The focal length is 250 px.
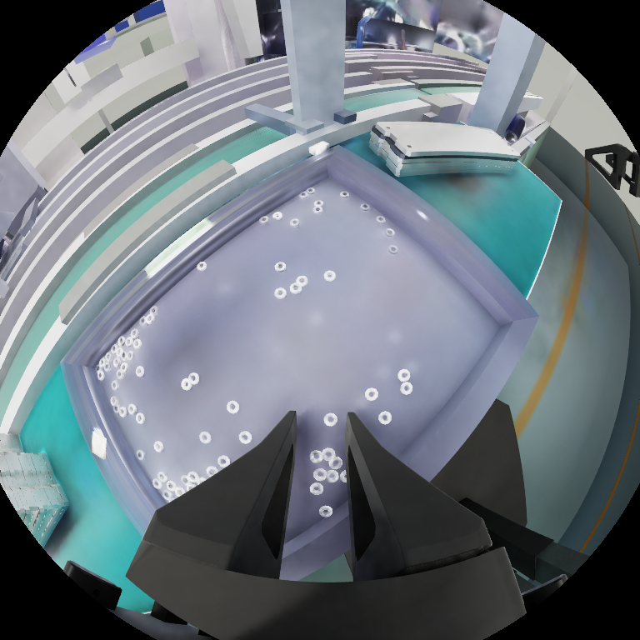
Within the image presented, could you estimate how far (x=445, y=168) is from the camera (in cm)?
17.1

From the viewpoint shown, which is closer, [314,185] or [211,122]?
[314,185]

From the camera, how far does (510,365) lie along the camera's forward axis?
0.360 ft

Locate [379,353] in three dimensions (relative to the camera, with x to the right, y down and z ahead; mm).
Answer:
(30, 17, 123)

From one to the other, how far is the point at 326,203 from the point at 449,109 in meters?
0.28

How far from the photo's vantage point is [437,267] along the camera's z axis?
13.9 cm

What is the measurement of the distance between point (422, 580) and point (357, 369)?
0.10 meters

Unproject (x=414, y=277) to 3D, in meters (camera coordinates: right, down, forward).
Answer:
(0.056, -0.025, 0.137)

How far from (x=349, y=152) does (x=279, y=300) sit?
13.5cm

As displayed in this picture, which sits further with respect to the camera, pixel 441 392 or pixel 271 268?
pixel 271 268

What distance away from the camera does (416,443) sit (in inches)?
4.09

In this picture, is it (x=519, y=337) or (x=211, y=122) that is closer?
(x=519, y=337)

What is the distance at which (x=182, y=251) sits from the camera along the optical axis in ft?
0.44

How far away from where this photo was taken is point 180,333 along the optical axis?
4.97 inches

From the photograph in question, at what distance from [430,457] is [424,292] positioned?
0.294 ft

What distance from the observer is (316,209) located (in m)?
0.15

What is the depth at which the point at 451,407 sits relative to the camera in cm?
10.7
